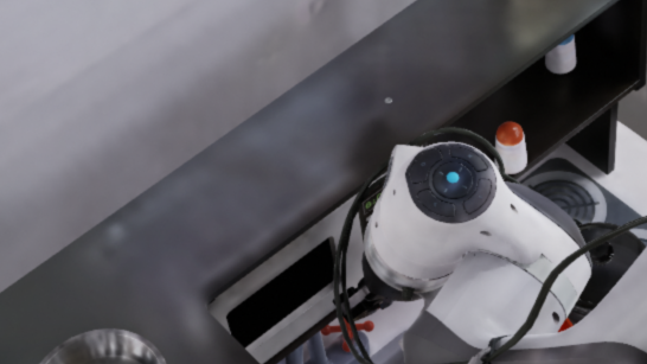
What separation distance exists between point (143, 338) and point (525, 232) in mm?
353

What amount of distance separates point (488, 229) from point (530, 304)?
0.067 m

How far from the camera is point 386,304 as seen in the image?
141.9 cm

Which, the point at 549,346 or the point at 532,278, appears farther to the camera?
the point at 532,278

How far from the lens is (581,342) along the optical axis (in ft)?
3.326

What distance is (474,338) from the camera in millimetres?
1107

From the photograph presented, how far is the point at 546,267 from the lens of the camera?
114.8 cm

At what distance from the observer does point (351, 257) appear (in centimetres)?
145.6

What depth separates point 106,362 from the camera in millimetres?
1294

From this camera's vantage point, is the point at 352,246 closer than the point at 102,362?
No

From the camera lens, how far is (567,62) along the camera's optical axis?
5.356 ft

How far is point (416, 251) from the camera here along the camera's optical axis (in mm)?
1171

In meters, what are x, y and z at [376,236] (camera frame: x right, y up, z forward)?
(0.044, -0.046, 1.231)

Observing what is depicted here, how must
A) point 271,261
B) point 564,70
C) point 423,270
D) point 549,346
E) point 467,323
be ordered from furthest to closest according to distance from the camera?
point 564,70 → point 271,261 → point 423,270 → point 467,323 → point 549,346

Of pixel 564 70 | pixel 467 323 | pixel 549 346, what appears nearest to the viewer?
pixel 549 346

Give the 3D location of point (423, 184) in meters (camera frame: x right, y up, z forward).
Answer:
(0.077, -0.002, 1.128)

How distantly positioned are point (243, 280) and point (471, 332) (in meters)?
0.305

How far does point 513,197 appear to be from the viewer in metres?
1.149

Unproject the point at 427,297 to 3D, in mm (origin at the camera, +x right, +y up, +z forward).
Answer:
(90, -100, 1277)

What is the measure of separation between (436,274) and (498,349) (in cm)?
17.0

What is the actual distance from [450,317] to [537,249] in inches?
3.43

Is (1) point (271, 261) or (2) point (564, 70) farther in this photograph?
(2) point (564, 70)

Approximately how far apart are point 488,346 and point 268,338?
1.321 ft
